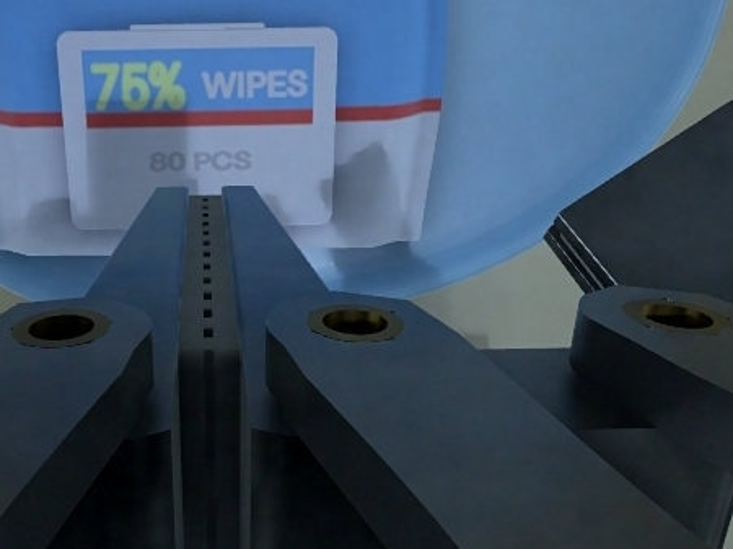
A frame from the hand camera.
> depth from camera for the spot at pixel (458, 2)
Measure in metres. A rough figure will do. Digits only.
0.28
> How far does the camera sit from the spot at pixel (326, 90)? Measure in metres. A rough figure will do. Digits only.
0.23
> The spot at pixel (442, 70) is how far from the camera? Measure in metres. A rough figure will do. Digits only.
0.27
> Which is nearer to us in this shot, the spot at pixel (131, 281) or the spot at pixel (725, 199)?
spot at pixel (131, 281)
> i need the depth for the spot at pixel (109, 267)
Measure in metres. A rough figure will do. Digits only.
0.07
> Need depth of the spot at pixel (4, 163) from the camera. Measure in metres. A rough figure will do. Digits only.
0.23
